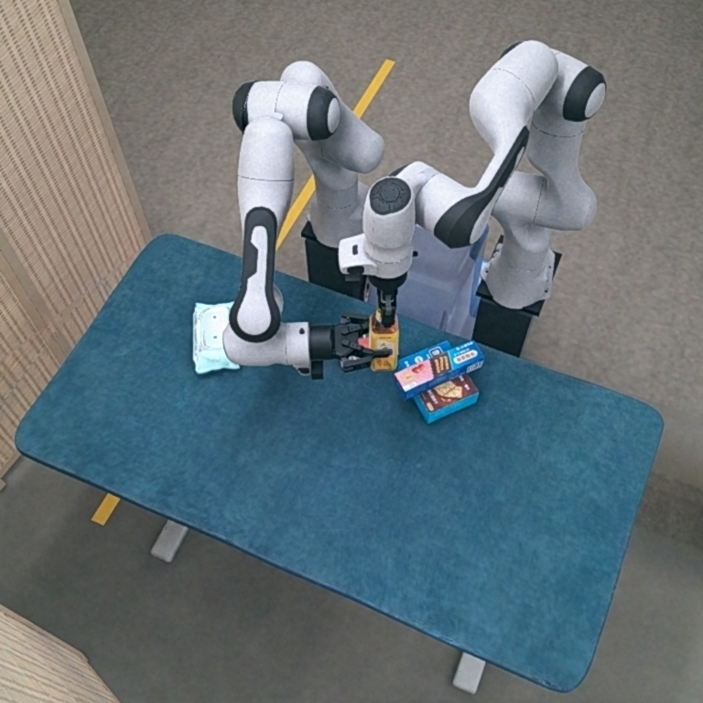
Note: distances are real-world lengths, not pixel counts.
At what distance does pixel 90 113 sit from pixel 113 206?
353mm

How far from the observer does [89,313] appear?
9.062 feet

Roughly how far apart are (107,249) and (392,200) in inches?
63.47

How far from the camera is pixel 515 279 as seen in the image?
2.046 meters

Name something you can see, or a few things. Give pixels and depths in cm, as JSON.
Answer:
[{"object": "cookie box", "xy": [435, 397], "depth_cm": 194.8}]

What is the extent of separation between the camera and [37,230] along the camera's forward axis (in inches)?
92.76

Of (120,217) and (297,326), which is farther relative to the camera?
(120,217)

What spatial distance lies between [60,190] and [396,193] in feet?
4.537

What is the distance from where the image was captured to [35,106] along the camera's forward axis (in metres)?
2.146

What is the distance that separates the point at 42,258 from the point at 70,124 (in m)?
0.400

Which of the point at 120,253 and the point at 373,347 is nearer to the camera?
the point at 373,347

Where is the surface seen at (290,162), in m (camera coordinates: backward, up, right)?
(-1.600, 0.364, -0.117)

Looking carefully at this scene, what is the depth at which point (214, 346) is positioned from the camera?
2020mm

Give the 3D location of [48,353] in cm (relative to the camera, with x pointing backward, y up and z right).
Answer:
(-264.9, -0.7, -96.6)

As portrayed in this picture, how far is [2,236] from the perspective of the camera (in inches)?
87.85

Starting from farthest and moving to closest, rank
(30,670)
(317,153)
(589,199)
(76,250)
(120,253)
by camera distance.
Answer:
(120,253) > (76,250) > (317,153) > (589,199) > (30,670)

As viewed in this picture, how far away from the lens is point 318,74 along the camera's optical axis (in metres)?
1.700

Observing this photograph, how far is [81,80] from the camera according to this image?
2263 mm
